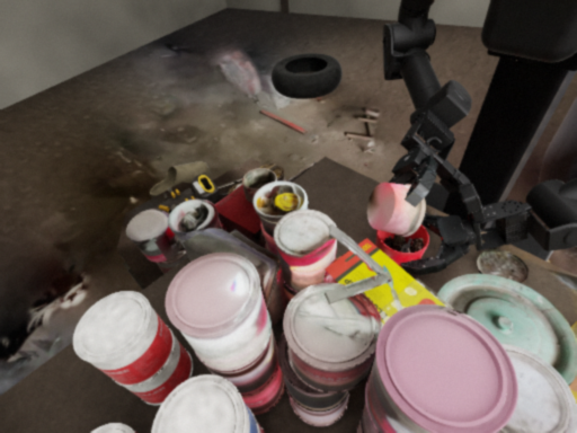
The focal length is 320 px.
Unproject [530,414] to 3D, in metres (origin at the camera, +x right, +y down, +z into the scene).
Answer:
(0.259, 0.212, 0.339)

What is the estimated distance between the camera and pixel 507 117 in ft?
2.797

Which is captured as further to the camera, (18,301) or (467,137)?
(467,137)

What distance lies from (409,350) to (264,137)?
2262 millimetres

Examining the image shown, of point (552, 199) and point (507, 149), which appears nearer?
point (552, 199)

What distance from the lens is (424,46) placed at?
2.826 feet

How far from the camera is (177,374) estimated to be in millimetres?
559

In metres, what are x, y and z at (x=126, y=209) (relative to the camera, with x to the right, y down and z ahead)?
(-1.005, -0.046, 1.967)

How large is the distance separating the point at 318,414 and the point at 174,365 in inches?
9.98

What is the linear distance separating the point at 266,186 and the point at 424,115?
387mm

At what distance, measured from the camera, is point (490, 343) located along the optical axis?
0.275m

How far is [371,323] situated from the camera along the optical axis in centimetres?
37.5

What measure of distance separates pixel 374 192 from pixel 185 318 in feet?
1.494

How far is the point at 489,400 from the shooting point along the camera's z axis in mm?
248

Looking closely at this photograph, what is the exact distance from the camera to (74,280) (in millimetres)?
1624

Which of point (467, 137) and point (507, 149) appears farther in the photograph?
point (467, 137)

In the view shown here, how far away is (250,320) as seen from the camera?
0.357 meters
